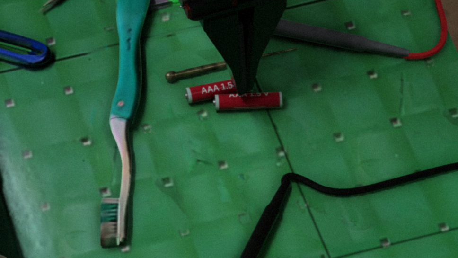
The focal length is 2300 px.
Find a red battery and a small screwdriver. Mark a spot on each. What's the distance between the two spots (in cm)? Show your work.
Red battery: at (251, 102), depth ~ 144.4 cm
Small screwdriver: at (215, 66), depth ~ 146.6 cm
Offset across the image ~ 3.3 cm
Depth offset = 146.6 - 144.4 = 2.2 cm
Straight-line distance = sqrt(offset across the image**2 + depth offset**2) = sqrt(3.3**2 + 2.2**2) = 4.0 cm
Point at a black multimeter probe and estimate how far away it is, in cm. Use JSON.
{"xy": [259, 235], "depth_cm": 137.8}
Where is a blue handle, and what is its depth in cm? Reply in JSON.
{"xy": [39, 58], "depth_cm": 145.8}
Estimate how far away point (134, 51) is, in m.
1.457
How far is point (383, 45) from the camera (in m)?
1.479
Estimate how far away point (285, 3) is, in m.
1.383
